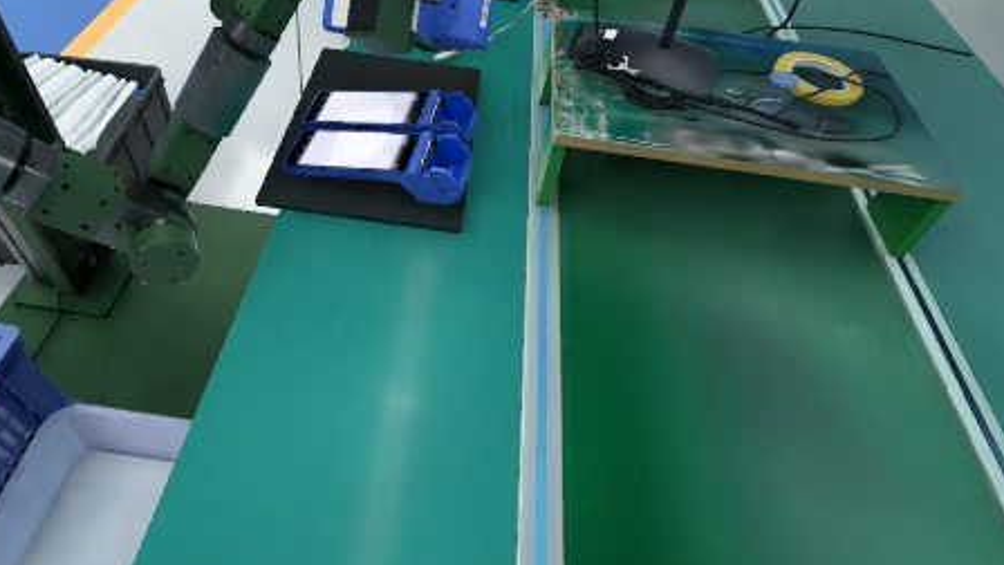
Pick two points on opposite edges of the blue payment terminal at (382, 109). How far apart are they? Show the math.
Actual span: about 22.9 cm
Endpoints: (311, 101), (477, 121)
Span in pixels = sqrt((477 - 311)^2 + (121 - 101)^2) = 167 px
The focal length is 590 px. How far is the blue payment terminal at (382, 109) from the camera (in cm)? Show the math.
Depth = focal length * actual span / span in pixels = 590 * 22.9 / 167 = 80.9 cm
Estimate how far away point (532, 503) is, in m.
0.513
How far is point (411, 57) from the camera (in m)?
0.943
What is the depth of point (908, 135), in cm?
72.5
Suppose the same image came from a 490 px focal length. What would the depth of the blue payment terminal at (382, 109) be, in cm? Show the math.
Depth = focal length * actual span / span in pixels = 490 * 22.9 / 167 = 67.2 cm
